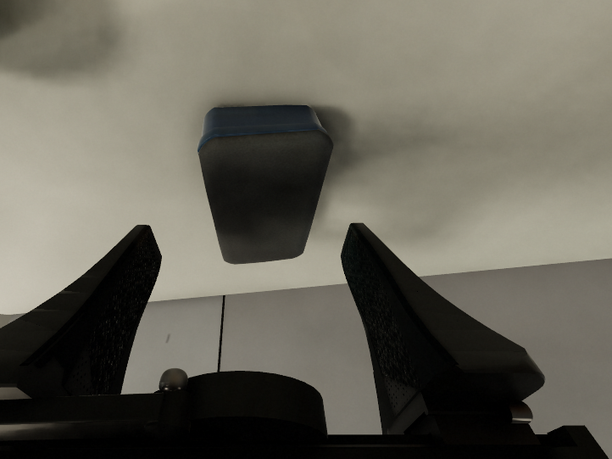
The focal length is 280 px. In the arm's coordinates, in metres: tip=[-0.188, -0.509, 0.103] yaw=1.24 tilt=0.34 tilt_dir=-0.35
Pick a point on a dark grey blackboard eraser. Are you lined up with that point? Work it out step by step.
Dark grey blackboard eraser: pixel (255, 153)
Where the gripper would land: (253, 210)
Gap right in the picture ≈ 0.002 m
Gap up in the picture ≈ 0.038 m
Picture right, in the arm's axes = (cos(yaw), sin(yaw)) = (cos(1.24), sin(1.24)) = (0.325, 0.946)
Picture up, in the arm's axes = (-sin(yaw), cos(yaw)) = (-0.946, 0.325)
Move = gap right · picture right + gap up · picture up = 0.002 · (0.325, 0.946) + 0.038 · (-0.946, 0.325) = (-0.035, 0.014) m
Goal = tip + move = (-0.188, -0.509) + (-0.035, 0.014) = (-0.223, -0.495) m
Distance to move = √((-0.035)² + 0.014²) = 0.038 m
Lined up (within 0.02 m)? 0.038 ≥ 0.02, so no
